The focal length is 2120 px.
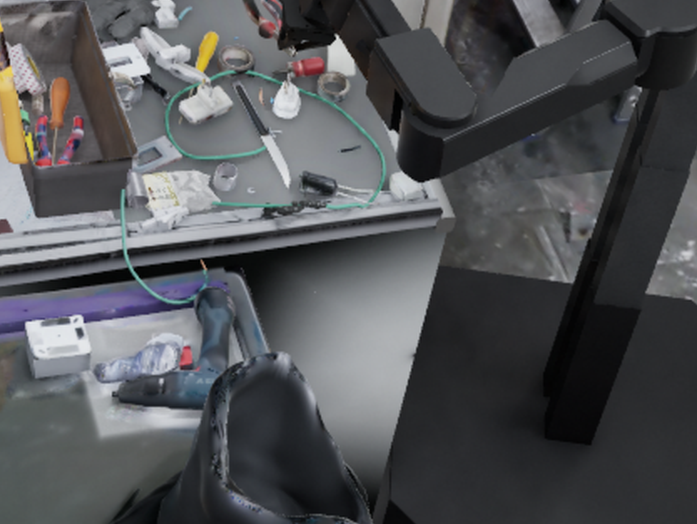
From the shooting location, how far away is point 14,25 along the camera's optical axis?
3.044 metres

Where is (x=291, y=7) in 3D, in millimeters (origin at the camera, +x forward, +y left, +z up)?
(2890, 77, 347)

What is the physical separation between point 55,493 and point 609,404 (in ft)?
4.364

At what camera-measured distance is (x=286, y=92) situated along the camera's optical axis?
122.46 inches

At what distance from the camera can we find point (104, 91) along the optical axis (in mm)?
2973

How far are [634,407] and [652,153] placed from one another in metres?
0.704

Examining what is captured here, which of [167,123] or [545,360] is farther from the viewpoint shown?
[545,360]

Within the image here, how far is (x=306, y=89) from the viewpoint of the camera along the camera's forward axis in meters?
3.175

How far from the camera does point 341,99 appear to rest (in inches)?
124.56

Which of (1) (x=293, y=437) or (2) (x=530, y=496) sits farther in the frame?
(2) (x=530, y=496)

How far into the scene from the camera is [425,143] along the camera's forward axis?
2600mm

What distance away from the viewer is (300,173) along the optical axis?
10.011 ft

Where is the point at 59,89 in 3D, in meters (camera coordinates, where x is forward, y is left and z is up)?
(3.044, 0.417, 0.248)

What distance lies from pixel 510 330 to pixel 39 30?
3.731ft

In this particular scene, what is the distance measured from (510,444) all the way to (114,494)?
109.9 centimetres

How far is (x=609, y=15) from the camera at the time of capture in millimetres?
2760

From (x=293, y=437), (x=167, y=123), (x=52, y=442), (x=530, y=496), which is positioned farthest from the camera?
(x=530, y=496)
